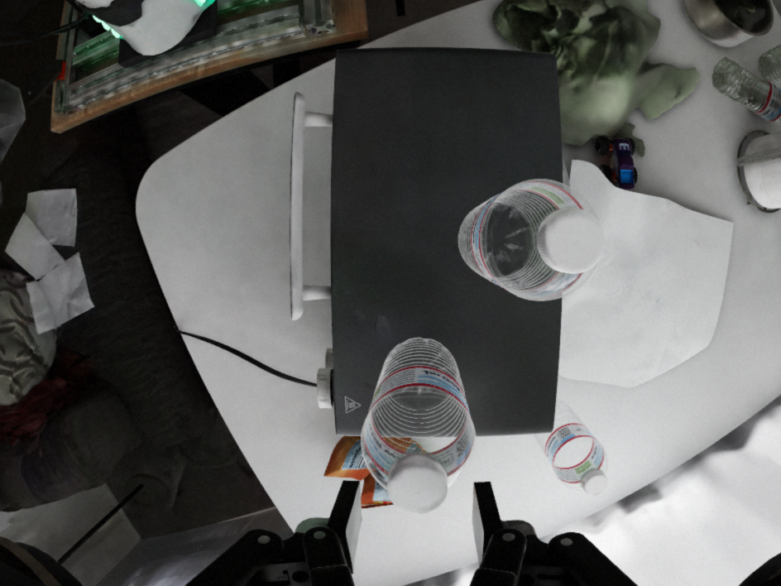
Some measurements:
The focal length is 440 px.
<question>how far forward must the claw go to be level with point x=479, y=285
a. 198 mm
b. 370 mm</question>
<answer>a</answer>
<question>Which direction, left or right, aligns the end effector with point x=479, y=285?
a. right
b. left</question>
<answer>a</answer>
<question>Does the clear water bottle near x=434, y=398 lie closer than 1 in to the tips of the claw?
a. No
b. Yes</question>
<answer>a</answer>
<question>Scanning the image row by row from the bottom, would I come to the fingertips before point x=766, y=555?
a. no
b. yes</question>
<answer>a</answer>
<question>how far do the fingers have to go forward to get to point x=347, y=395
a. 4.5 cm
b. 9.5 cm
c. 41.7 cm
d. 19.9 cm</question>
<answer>d</answer>
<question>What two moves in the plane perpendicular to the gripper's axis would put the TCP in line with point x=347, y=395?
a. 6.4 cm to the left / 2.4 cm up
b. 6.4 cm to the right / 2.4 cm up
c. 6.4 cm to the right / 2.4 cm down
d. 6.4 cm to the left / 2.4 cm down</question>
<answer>d</answer>
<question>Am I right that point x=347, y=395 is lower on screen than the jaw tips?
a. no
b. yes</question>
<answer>a</answer>
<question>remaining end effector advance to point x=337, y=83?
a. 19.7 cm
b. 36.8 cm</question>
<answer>a</answer>
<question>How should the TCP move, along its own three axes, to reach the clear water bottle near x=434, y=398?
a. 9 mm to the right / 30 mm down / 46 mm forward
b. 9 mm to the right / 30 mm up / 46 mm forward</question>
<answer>b</answer>
